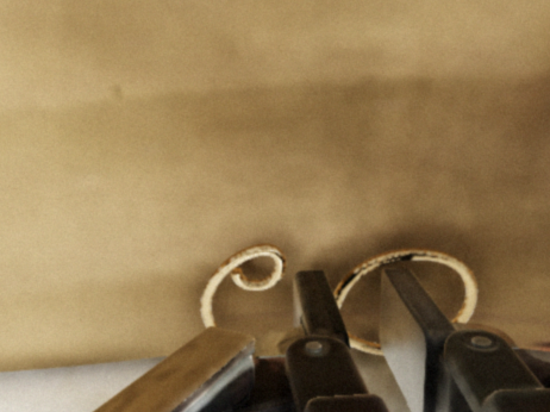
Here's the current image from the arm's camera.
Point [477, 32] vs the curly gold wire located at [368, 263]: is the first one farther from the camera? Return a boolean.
False
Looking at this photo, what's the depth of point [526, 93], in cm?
Around 14.1 cm
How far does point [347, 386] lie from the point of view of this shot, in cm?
Around 11.1 cm
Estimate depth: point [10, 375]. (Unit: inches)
Around 7.1 in
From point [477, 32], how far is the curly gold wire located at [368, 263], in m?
Around 0.060 m
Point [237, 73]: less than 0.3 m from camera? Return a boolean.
True
